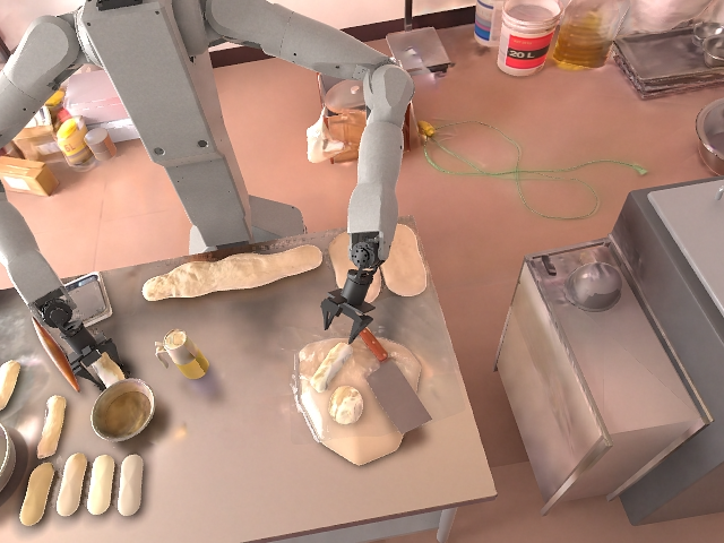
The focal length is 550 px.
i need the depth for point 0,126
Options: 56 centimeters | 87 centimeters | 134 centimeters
134 centimeters

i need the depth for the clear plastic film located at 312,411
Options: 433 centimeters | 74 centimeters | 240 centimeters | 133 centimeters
133 centimeters

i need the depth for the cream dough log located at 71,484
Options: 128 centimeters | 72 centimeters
128 centimeters

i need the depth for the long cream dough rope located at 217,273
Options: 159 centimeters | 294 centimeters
159 centimeters

